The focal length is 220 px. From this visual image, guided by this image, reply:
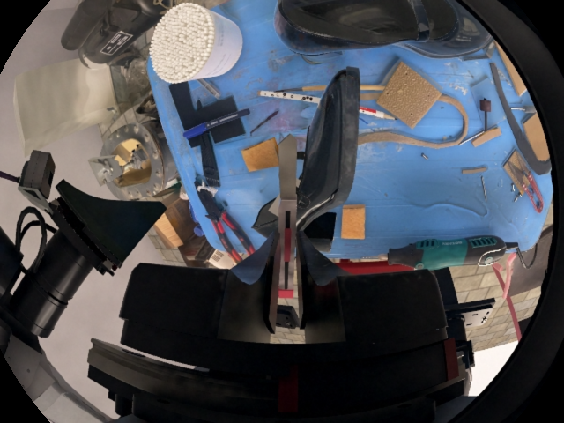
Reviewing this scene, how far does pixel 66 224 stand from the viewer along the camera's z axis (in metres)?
0.125

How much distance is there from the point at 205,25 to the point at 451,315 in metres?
0.586

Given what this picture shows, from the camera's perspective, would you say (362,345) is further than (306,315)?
No

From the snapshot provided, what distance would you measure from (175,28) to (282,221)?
244 millimetres

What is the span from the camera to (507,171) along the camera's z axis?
17.4 centimetres

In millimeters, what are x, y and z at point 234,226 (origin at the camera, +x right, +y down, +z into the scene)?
(-83, 26, 374)

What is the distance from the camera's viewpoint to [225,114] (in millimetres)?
281

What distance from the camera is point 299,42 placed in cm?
12.9

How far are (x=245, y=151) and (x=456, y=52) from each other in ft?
0.980

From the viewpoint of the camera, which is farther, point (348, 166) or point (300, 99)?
point (300, 99)

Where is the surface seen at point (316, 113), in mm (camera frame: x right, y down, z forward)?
(32, -91, 185)

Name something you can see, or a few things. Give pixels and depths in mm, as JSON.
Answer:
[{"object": "black shoe", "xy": [330, 126], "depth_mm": 170}, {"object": "textured brown square", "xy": [402, 94], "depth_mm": 189}, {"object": "black sheet", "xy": [190, 113], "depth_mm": 297}]

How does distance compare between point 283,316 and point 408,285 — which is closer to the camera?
point 408,285

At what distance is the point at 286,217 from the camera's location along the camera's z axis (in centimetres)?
13.0

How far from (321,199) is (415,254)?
0.165 m

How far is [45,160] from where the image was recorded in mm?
114

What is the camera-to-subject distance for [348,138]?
164mm

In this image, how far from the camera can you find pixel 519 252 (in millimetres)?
187
